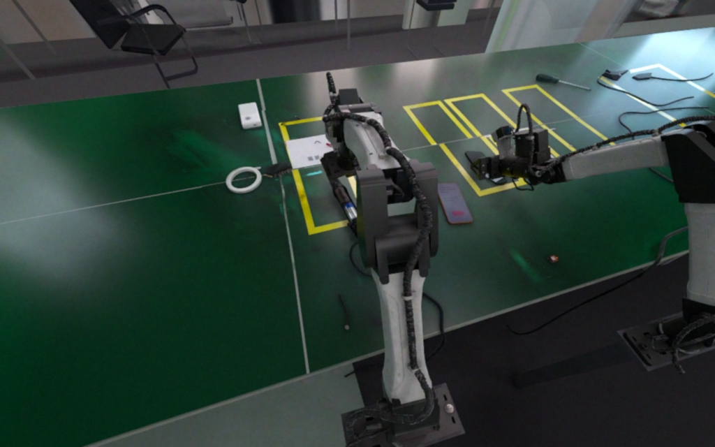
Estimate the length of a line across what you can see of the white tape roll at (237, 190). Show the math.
Real size ≈ 10.6 cm
Edge pixels: (226, 180), (260, 180)
Size in the image = 260 - 226 = 34 px
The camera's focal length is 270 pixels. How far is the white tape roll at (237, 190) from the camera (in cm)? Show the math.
Distance = focal length · real size / size in the image = 270 · 10.6 / 34 = 84.2 cm
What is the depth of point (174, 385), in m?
0.520
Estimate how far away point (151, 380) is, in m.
0.524
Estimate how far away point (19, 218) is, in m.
0.747
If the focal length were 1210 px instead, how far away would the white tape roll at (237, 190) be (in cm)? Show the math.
Distance = focal length · real size / size in the image = 1210 · 10.6 / 34 = 377.2 cm
